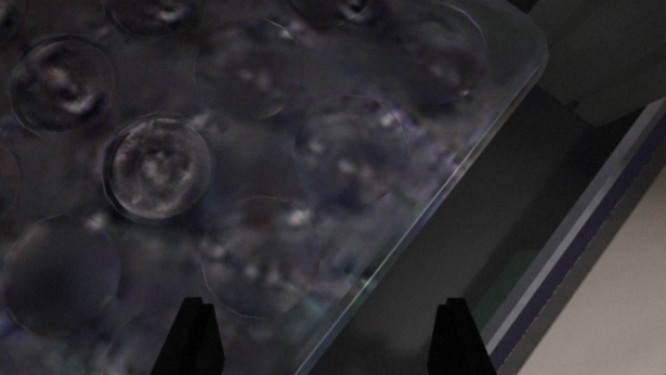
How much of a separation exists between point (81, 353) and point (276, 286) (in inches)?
3.27

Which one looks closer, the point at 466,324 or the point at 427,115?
the point at 466,324

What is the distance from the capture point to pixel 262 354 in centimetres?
17.4

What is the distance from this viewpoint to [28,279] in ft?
0.591

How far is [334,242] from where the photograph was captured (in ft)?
0.593

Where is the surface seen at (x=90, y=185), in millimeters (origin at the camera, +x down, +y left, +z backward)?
(-1, 105, -184)

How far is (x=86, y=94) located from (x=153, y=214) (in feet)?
0.210

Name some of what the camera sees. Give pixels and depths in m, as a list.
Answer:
- grey round cap (162, 181): 0.184 m

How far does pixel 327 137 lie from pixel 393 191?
0.124 feet

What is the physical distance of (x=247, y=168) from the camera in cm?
18.5

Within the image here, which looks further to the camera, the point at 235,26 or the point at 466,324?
the point at 235,26

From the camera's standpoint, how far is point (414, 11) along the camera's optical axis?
197 mm

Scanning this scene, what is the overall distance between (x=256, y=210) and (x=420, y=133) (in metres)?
0.080

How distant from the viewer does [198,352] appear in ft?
0.304

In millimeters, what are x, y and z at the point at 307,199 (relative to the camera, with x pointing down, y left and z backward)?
(5, 11, -183)

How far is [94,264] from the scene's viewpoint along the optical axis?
18.1 centimetres

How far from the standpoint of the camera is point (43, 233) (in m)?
0.183
